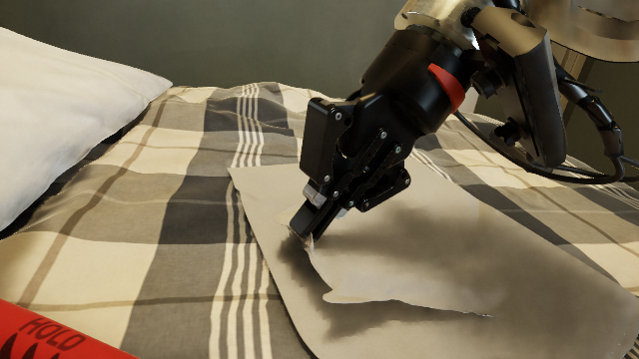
Please determine how far apart the surface at 60,182 and the surface at 290,191 are. In cm, please. Digits only.
28.8
Please determine how far apart the surface at 571,45 and the surface at 391,100 are. In cm, please. Digits only.
14.1
Please determine how far apart the surface at 353,278 and the surface at 146,17 are. In cm, please. Digits only.
195.9
